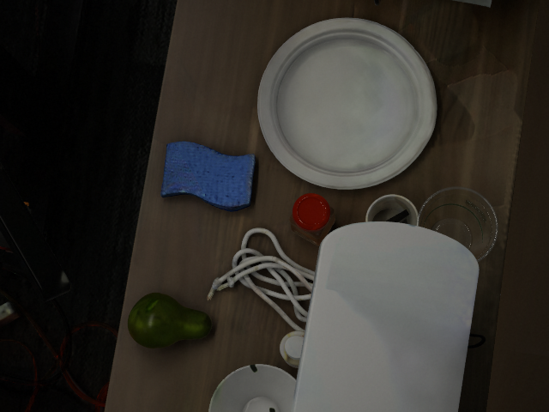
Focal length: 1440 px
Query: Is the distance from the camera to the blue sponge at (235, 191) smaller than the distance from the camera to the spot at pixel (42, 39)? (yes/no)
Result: yes
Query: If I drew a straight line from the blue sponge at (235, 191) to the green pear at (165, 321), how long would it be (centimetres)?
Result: 18 cm
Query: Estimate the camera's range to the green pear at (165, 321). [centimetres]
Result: 170 cm
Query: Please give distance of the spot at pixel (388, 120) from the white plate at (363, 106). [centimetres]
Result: 4 cm
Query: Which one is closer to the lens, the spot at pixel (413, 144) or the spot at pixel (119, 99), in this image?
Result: the spot at pixel (413, 144)
